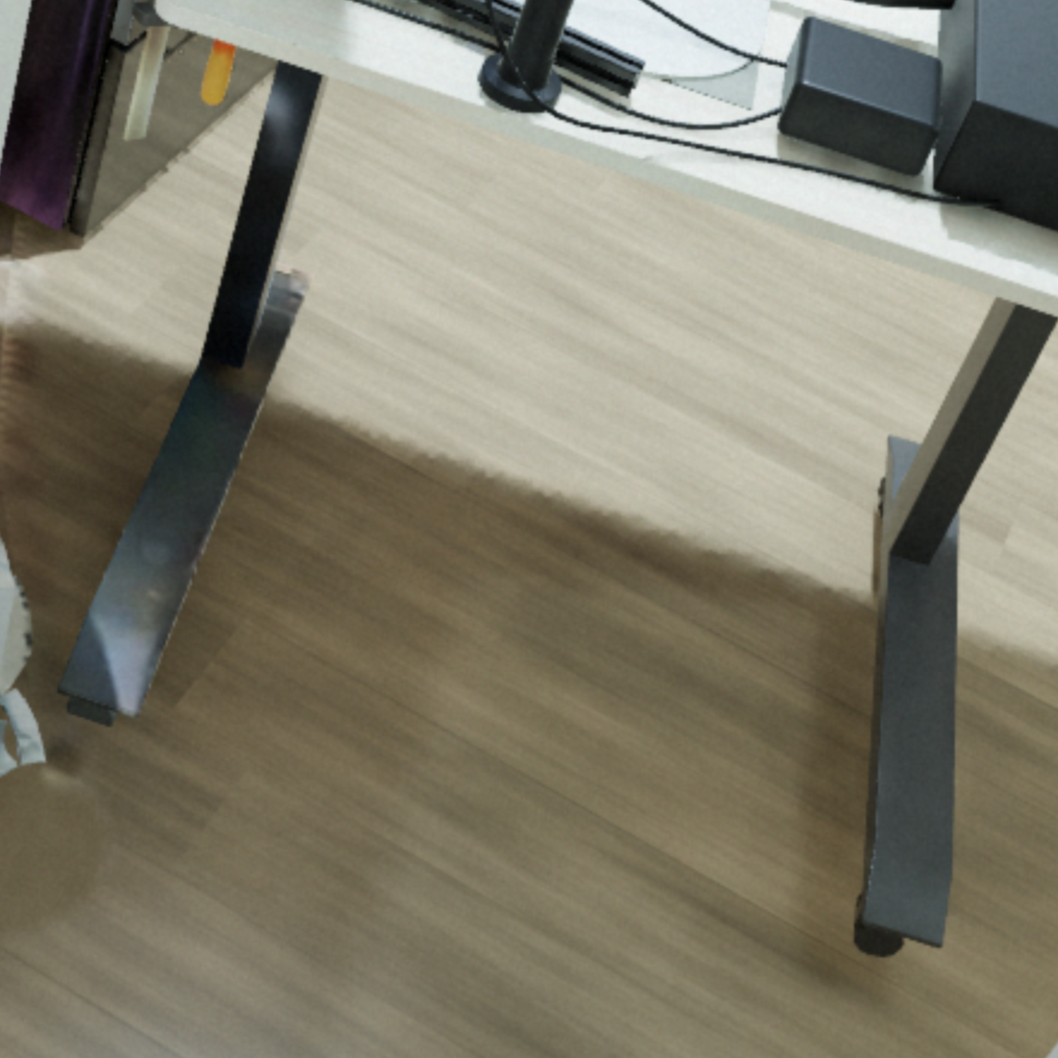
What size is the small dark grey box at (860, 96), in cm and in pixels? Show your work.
True span ≈ 13.0 cm
Edge pixels: (785, 71), (940, 123)
Apparent span = √((940 − 785)² + (123 − 71)²) = 163 px
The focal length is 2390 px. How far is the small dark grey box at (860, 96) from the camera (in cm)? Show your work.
Distance from the camera = focal length × true span / apparent span = 2390 × 13.0 / 163 = 190.6 cm
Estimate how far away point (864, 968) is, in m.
2.26
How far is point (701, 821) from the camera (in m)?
2.35
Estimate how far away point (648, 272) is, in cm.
302.5
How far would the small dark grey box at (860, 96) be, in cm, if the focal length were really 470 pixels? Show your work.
Distance from the camera = focal length × true span / apparent span = 470 × 13.0 / 163 = 37.5 cm
